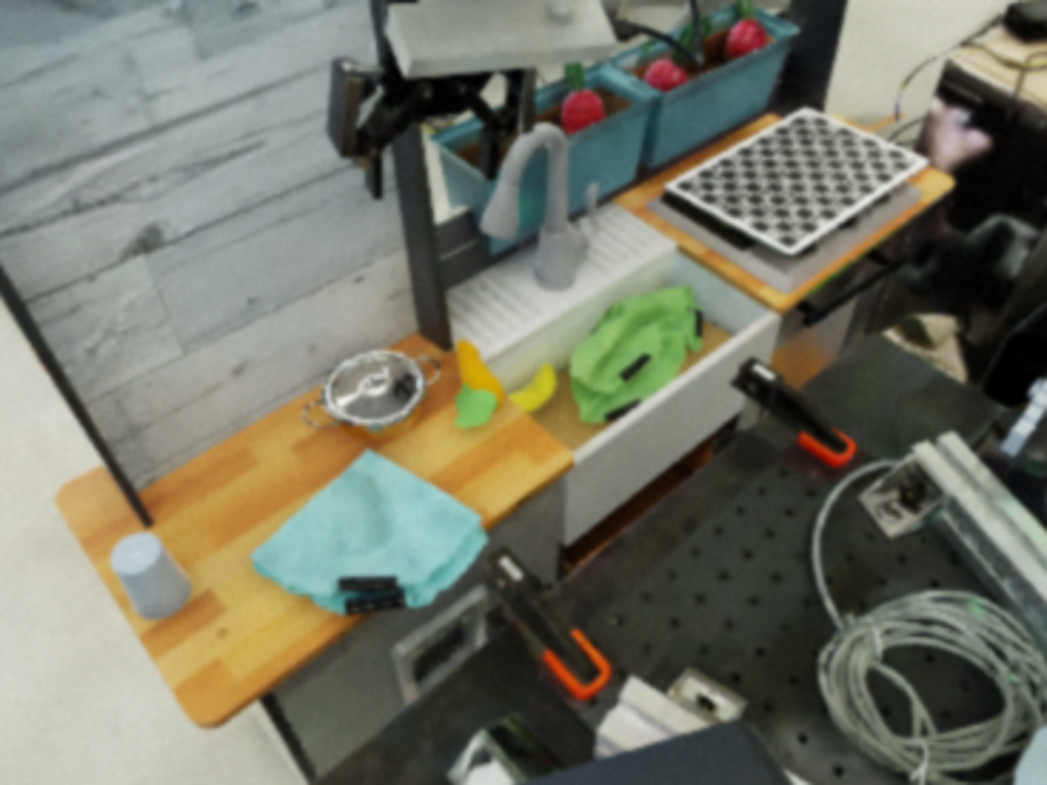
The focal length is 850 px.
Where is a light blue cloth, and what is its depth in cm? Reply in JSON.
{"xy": [372, 526], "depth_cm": 75.6}
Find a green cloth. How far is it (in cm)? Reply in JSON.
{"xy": [626, 366], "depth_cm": 100.9}
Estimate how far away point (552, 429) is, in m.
0.974
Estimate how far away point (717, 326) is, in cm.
108.1
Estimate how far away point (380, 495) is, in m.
0.785
